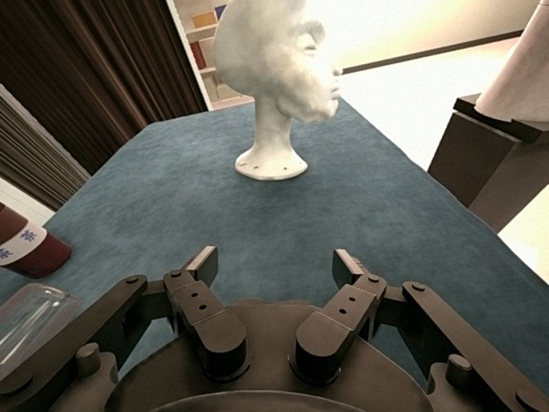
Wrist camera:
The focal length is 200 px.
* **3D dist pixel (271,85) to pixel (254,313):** 27.5 cm
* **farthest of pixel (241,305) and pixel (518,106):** pixel (518,106)
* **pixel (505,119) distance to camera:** 33.4 cm
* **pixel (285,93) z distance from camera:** 26.3 cm
